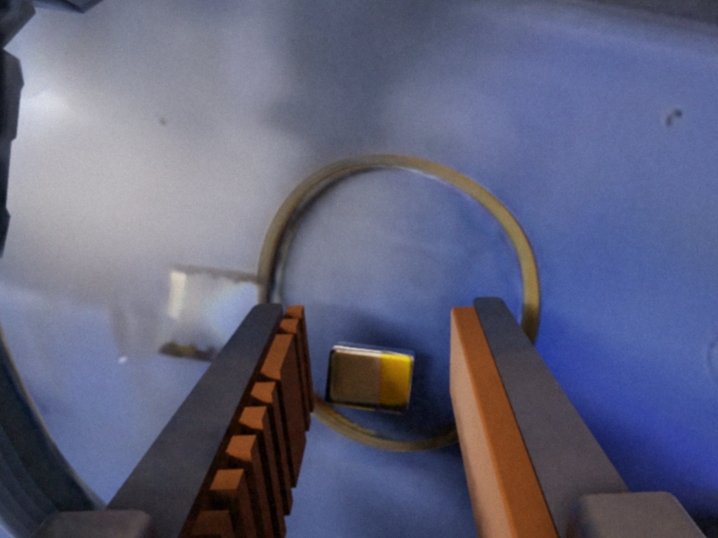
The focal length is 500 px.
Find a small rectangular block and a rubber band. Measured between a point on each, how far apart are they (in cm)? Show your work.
Small rectangular block: at (374, 379), depth ≈ 7.5 cm
Rubber band: at (482, 194), depth ≈ 7.8 cm
Gap across the image ≈ 3.3 cm
Depth gap = 7.8 - 7.5 = 0.3 cm
Straight-line distance = √(gap across the image² + depth gap²) = √(3.3² + 0.3²) = 3.3 cm
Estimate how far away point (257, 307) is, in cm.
6.7
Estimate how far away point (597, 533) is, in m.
0.028
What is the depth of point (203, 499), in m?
0.039
